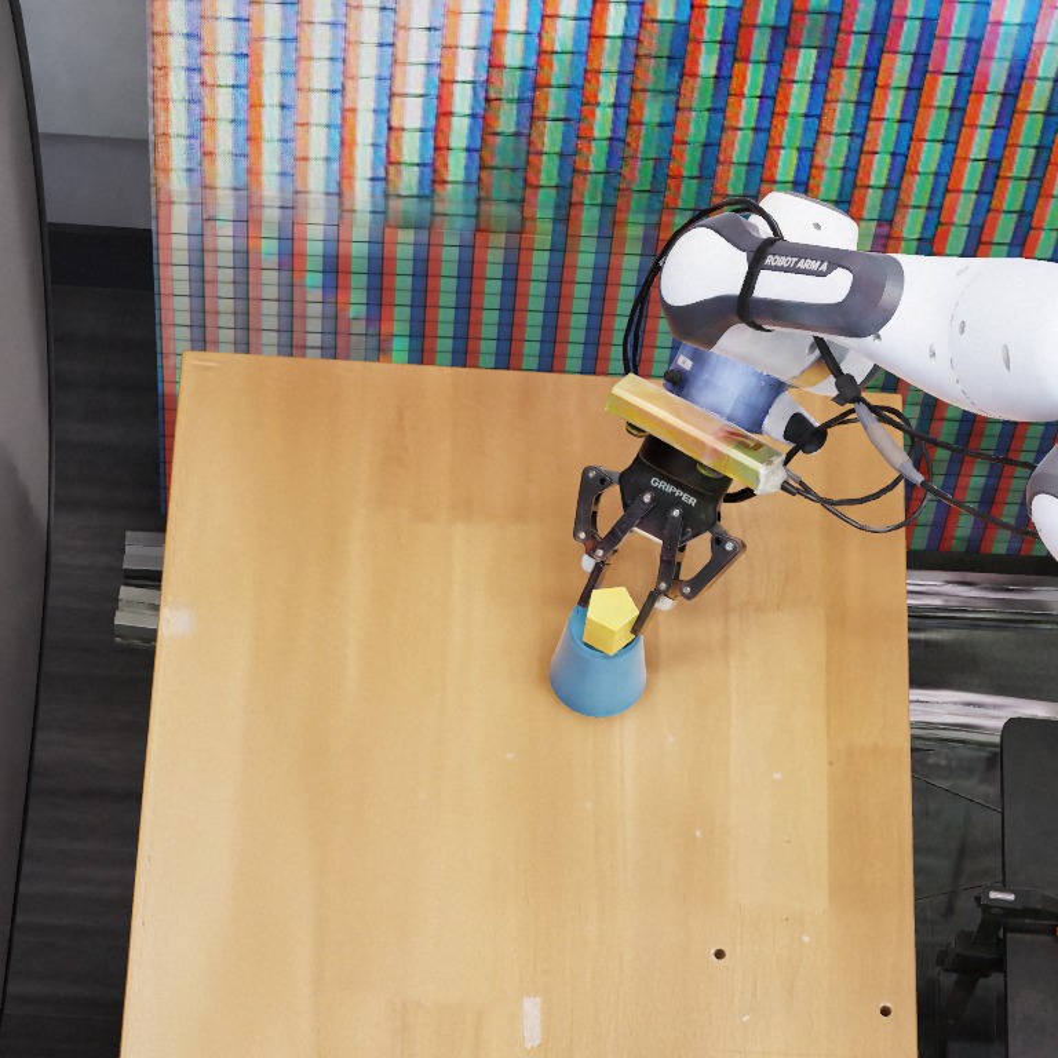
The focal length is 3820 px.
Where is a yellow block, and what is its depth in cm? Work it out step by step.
Position in the image: (605, 606)
Opposite edges: (606, 652), (617, 586)
Apparent size = √((617 - 606)² + (652 - 586)²) = 67 px
True size ≈ 5.3 cm
Distance = focal length · true size / apparent size = 3820 · 5.3 / 67 = 302.2 cm
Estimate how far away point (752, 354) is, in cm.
278.7
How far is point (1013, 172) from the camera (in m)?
3.297
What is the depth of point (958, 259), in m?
2.623
